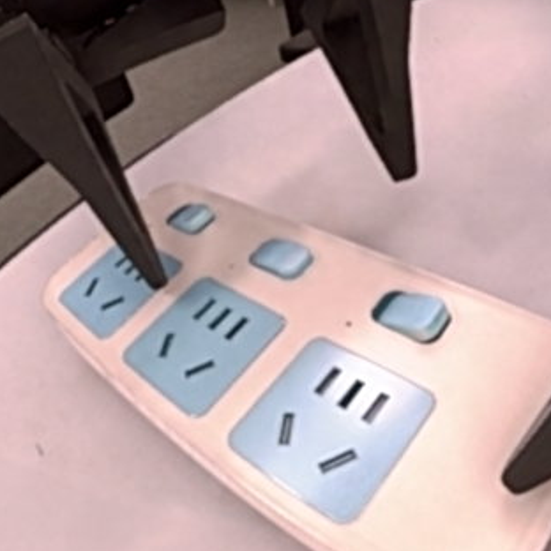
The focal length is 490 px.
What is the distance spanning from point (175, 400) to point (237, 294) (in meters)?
0.034

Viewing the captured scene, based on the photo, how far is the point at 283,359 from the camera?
0.112m

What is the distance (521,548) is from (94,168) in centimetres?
12.0

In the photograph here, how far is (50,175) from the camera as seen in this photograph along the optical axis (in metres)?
1.832

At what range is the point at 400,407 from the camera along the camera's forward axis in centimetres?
9.6

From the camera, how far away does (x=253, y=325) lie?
121 mm

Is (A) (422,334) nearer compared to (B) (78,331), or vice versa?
(A) (422,334)

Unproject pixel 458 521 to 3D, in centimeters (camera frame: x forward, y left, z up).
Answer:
(7.6, -3.2, -4.5)

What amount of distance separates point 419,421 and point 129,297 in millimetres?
90

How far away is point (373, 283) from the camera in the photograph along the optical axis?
0.121 m

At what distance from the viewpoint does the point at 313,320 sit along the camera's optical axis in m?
0.118

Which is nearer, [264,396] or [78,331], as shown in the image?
[264,396]

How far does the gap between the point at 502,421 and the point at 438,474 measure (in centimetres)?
1.7

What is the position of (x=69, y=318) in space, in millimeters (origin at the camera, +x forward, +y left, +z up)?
(142, 64, -13)

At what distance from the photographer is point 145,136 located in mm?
1822

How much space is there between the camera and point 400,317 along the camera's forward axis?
0.109 metres
